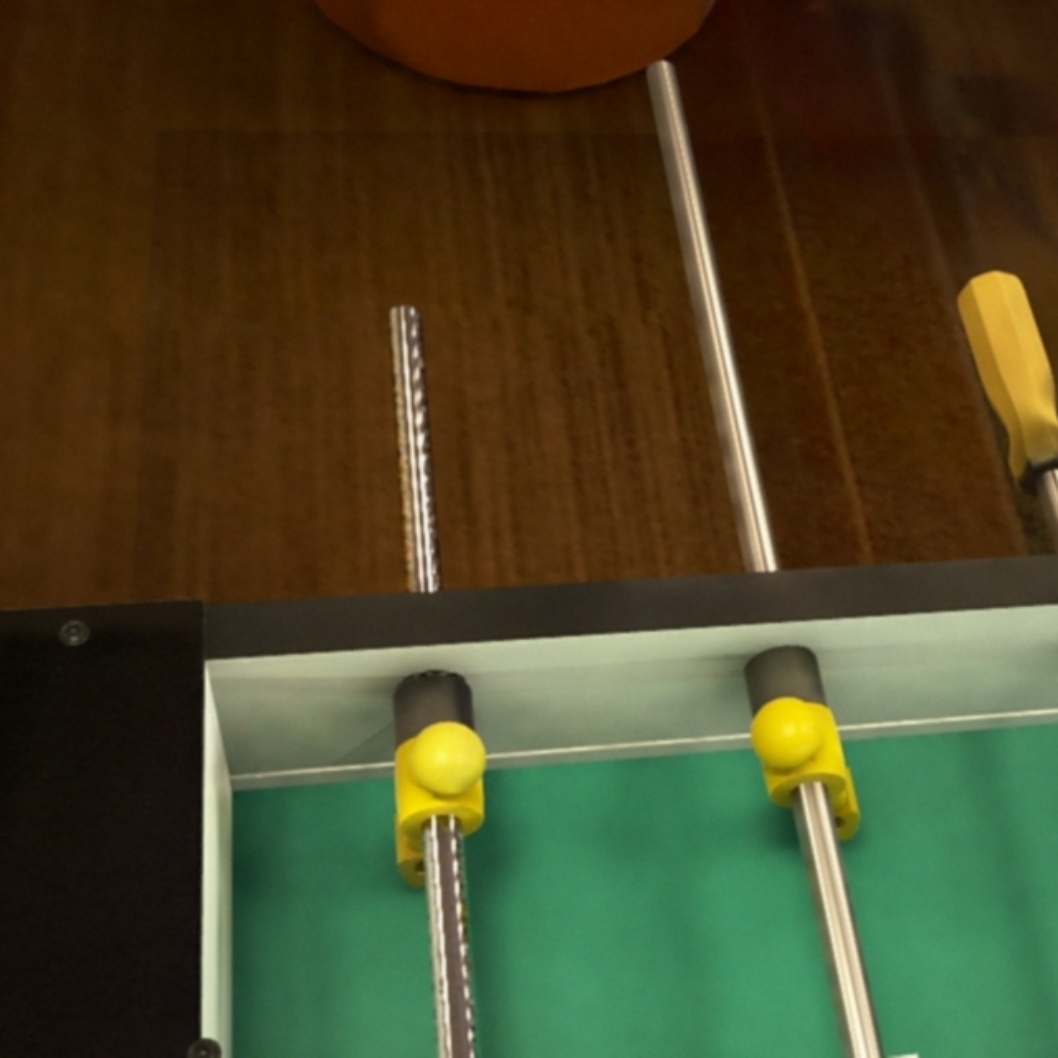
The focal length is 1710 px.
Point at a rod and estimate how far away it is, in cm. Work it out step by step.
Pixel: (805, 771)
Edge pixels: (769, 648), (884, 1052)
Size in the image = √((884 - 769)² + (1052 - 648)²) = 420 px
Physical size ≈ 17.1 cm
Distance = focal length × physical size / size in the image = 1710 × 17.1 / 420 = 69.6 cm
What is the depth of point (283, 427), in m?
1.760
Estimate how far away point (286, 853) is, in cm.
73.2
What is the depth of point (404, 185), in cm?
198.1
